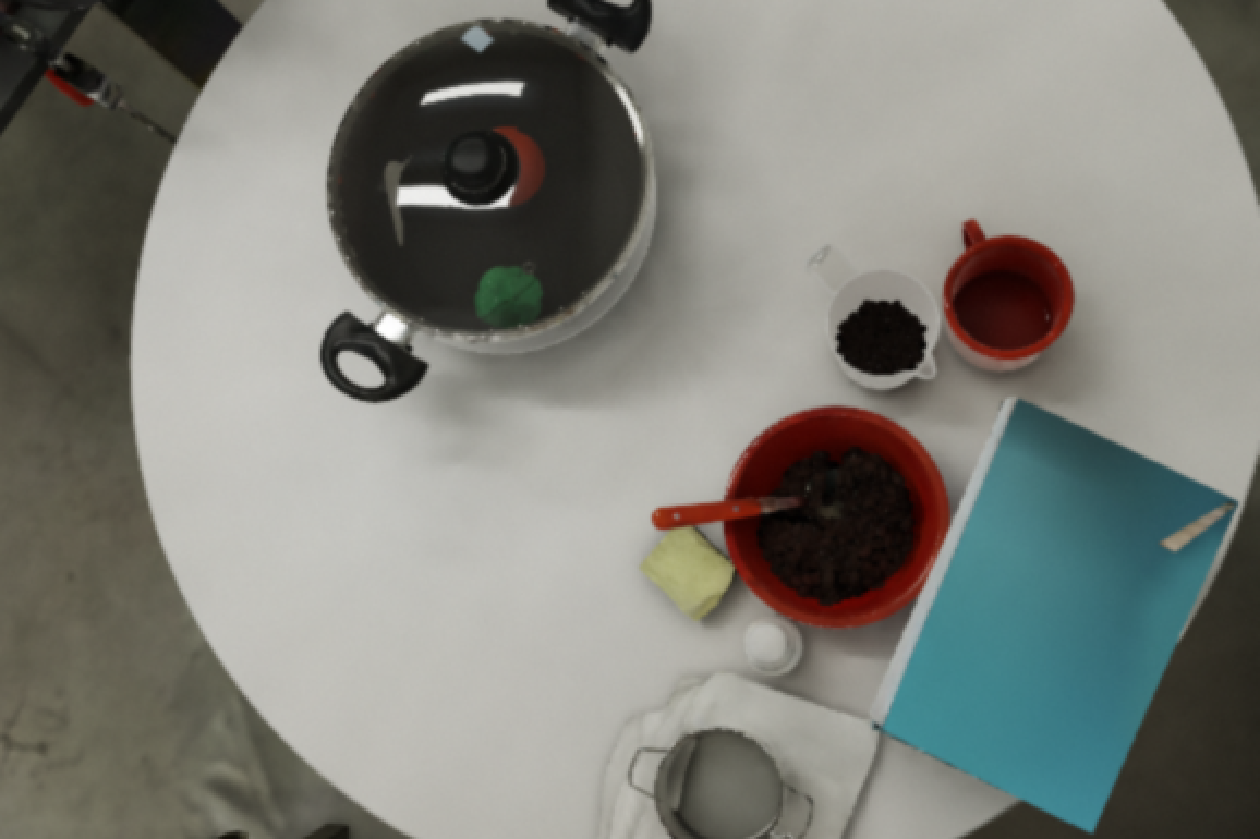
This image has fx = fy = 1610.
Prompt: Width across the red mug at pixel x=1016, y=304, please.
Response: about 0.3 ft

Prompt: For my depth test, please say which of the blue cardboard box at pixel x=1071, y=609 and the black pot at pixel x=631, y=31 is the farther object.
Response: the black pot

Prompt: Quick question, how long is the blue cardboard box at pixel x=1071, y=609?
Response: about 0.8 ft

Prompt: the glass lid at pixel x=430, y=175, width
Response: about 0.8 ft

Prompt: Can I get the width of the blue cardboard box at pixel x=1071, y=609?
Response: about 0.5 ft

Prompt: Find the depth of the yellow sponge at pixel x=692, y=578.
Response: about 4.0 ft

